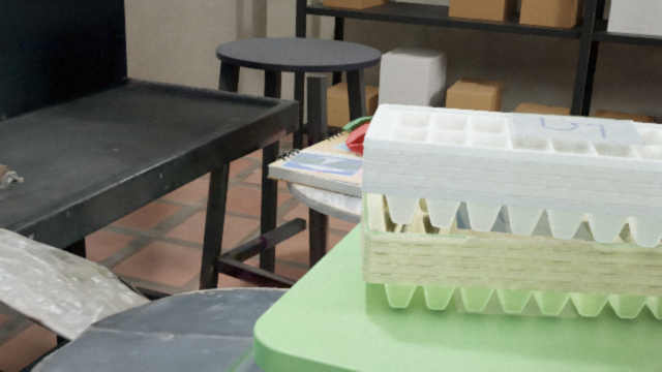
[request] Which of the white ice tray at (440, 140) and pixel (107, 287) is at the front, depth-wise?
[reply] Of the white ice tray at (440, 140) and pixel (107, 287), the one in front from the camera's view is the white ice tray at (440, 140).
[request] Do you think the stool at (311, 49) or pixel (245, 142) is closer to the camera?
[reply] Checking the stool at (311, 49) against pixel (245, 142), the one with less depth is pixel (245, 142).
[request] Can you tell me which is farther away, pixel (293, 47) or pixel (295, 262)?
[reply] Depth comparison of pixel (293, 47) and pixel (295, 262): the farther is pixel (295, 262).
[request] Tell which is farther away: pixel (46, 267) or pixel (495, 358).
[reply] Of pixel (46, 267) and pixel (495, 358), the camera is farther from pixel (46, 267).
